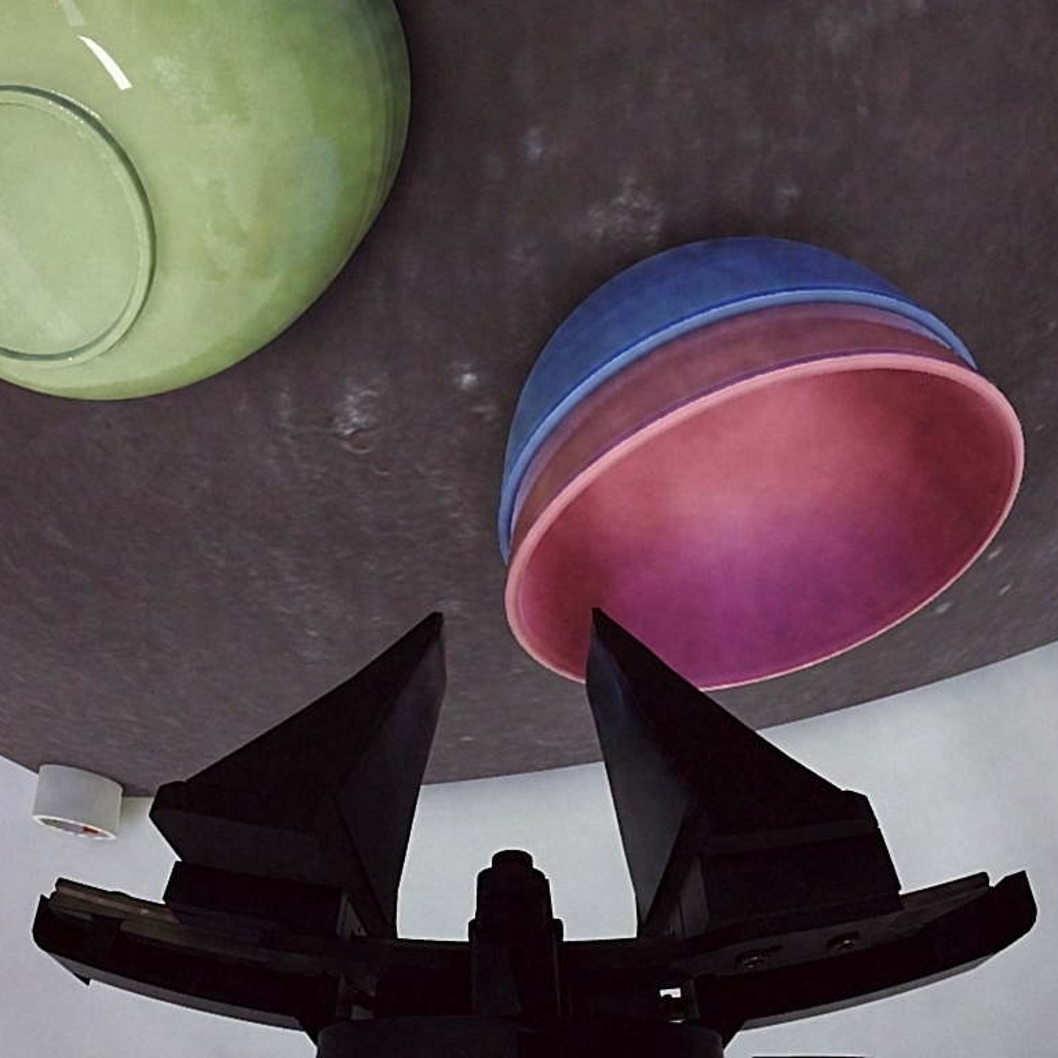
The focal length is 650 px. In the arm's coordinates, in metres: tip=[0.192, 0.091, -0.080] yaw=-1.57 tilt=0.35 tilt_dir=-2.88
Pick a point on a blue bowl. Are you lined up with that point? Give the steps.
Blue bowl: at (701, 283)
Going straight down, the gripper lands at: (516, 601)
Error right in the image ≈ 0.044 m
Error up in the image ≈ 0.065 m
Image right, in the arm's axes = (cos(yaw), sin(yaw)) = (cos(-1.57), sin(-1.57)) = (0.001, -1.000)
Image up, in the arm's axes = (-sin(yaw), cos(yaw)) = (1.000, 0.001)
Move = error right · image right + error up · image up = 0.044 · (0.001, -1.000) + 0.065 · (1.000, 0.001) = (0.065, -0.044) m
New position = tip + move = (0.192, 0.091) + (0.065, -0.044) = (0.257, 0.047) m
Distance to move = √(0.065² + (-0.044)²) = 0.078 m
Lined up (within 0.02 m)? 0.078 ≥ 0.02, so no
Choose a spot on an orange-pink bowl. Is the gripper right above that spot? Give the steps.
Orange-pink bowl: at (708, 539)
Going straight down, the gripper lands at: (516, 601)
Error right in the image ≈ 0.076 m
Error up in the image ≈ -0.055 m (measured in the arm's xy plane; from this camera angle, the point appears above the landing spot)
Image right, in the arm's axes = (cos(yaw), sin(yaw)) = (cos(-1.57), sin(-1.57)) = (0.001, -1.000)
Image up, in the arm's axes = (-sin(yaw), cos(yaw)) = (1.000, 0.001)
Move = error right · image right + error up · image up = 0.076 · (0.001, -1.000) + (-0.055) · (1.000, 0.001) = (-0.055, -0.076) m
New position = tip + move = (0.192, 0.091) + (-0.055, -0.076) = (0.137, 0.015) m
Distance to move = √((-0.055)² + (-0.076)²) = 0.094 m
Lined up (within 0.02 m)? 0.094 ≥ 0.02, so no
